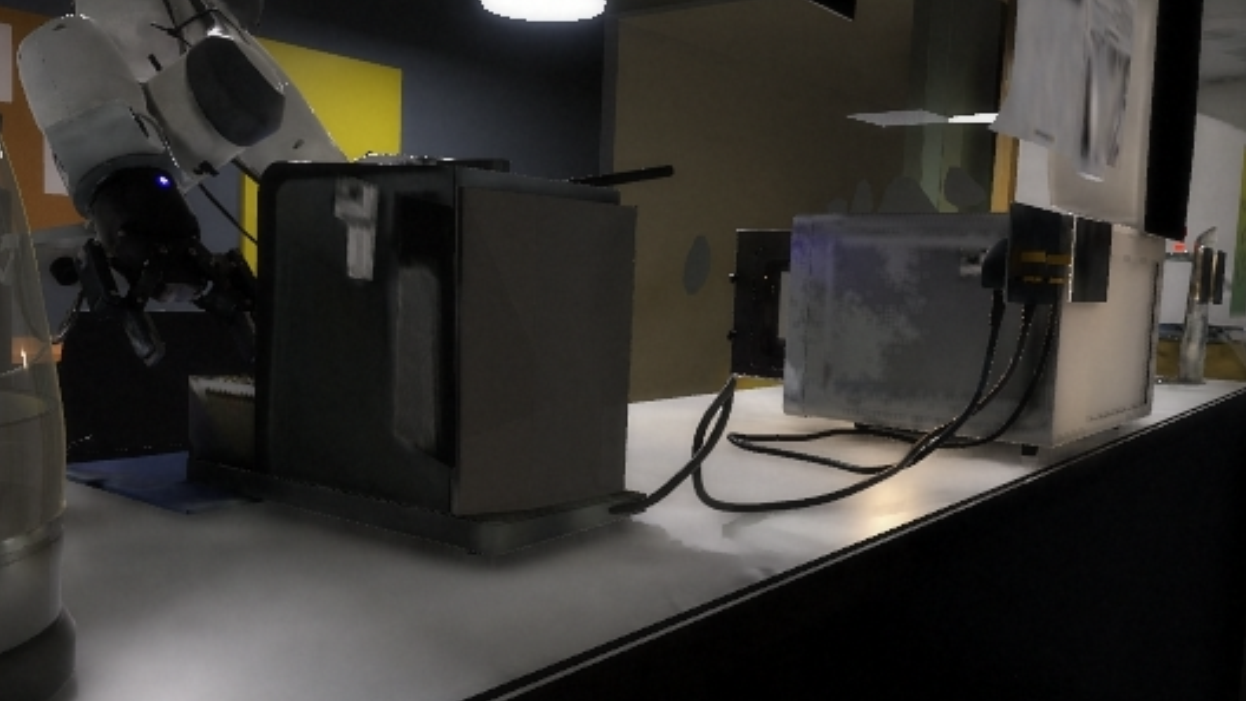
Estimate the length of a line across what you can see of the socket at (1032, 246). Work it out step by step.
Actual size ≈ 8.5 cm
Endpoints: (1028, 304), (1036, 208)
Apparent size = √((1036 − 1028)² + (304 − 208)²) = 96 px
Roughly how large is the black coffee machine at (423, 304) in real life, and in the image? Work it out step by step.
Actual size ≈ 23.3 cm
Endpoints: (413, 535), (430, 156)
Apparent size = √((430 − 413)² + (535 − 156)²) = 379 px
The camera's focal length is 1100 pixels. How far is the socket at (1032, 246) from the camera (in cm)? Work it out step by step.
Depth = focal length × actual size ÷ apparent size = 1100 × 8.5 ÷ 96 = 97.4 cm
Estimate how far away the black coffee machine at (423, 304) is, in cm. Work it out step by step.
Depth = focal length × actual size ÷ apparent size = 1100 × 23.3 ÷ 379 = 67.6 cm
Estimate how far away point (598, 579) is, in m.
0.63
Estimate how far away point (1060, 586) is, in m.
1.15
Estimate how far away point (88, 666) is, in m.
0.47
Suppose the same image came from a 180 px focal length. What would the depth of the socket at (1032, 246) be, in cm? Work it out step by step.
Depth = focal length × actual size ÷ apparent size = 180 × 8.5 ÷ 96 = 15.9 cm
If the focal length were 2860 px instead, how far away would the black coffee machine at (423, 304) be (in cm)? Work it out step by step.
Depth = focal length × actual size ÷ apparent size = 2860 × 23.3 ÷ 379 = 175.8 cm
